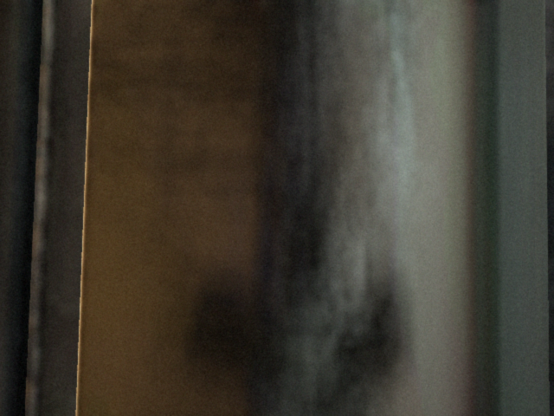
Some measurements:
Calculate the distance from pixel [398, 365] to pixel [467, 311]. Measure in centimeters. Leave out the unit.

1.7

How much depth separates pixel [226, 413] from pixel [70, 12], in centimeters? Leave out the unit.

4.3

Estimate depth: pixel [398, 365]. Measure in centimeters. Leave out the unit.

10.7

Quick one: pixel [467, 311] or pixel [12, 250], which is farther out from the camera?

pixel [12, 250]

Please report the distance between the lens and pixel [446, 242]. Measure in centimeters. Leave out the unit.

11.2

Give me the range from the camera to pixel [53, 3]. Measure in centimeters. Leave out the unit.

14.6

